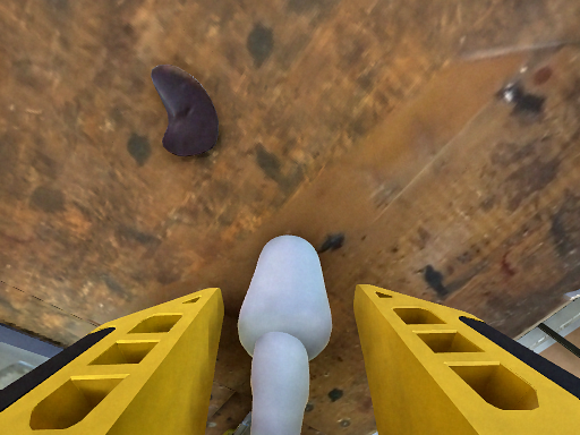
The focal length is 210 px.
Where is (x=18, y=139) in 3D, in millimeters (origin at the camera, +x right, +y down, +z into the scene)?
(-111, -32, 88)

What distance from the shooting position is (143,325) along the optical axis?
6.2 centimetres

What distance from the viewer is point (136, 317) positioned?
0.063 meters

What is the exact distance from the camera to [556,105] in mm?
85

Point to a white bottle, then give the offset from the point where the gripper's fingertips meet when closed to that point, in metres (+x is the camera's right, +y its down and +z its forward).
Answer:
[286, 303], offset (-0.001, -0.005, -0.023)

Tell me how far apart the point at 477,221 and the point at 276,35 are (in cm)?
11.8

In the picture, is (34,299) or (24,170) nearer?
(24,170)

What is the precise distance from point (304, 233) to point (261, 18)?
84 mm

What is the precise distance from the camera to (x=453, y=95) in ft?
0.274

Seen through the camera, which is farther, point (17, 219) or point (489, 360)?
point (17, 219)

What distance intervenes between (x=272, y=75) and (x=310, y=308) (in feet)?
0.277

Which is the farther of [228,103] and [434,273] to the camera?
[434,273]

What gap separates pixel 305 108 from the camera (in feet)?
0.278

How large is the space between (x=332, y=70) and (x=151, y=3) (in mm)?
67

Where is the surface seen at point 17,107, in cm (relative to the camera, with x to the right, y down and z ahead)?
(-10.7, -4.3, 8.4)

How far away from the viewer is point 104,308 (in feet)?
0.384

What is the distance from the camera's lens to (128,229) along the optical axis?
0.101 m

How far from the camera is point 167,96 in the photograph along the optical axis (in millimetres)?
81
